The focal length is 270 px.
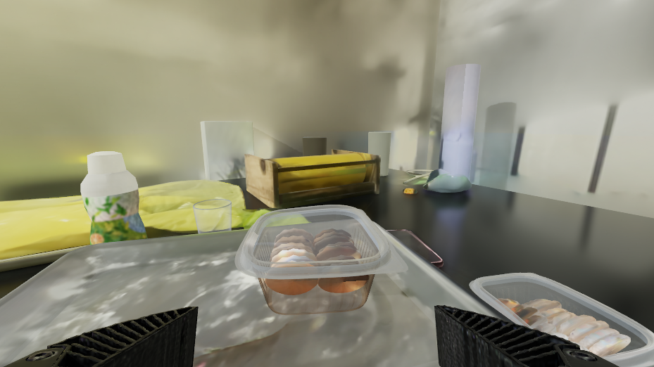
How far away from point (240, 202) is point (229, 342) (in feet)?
2.28

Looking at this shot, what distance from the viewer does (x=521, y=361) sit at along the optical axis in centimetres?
7.2

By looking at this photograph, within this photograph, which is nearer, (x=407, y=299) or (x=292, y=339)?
(x=292, y=339)

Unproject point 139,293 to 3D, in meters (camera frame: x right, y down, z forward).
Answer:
(-0.163, 0.096, 0.234)

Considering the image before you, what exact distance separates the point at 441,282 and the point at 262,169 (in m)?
0.69

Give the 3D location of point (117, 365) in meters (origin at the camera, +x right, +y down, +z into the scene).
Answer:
(-0.058, 0.051, 0.074)

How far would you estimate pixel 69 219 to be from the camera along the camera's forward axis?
21.41 inches

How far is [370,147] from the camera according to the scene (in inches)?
52.28

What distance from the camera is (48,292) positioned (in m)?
0.22

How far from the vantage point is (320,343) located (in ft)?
0.59

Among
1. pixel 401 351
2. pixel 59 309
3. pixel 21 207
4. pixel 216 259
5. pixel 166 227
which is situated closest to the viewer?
pixel 401 351

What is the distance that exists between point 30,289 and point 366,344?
267mm

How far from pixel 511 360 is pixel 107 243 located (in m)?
0.36

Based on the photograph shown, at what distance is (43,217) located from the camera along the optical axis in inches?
22.70

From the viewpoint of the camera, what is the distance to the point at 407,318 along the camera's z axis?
20.4 cm

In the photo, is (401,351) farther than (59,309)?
No

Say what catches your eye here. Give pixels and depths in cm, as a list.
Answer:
- wooden dispenser (267,192): 82.1 cm
- steel tray (55,255): 48.7 cm

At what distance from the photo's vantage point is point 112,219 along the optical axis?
41.3cm
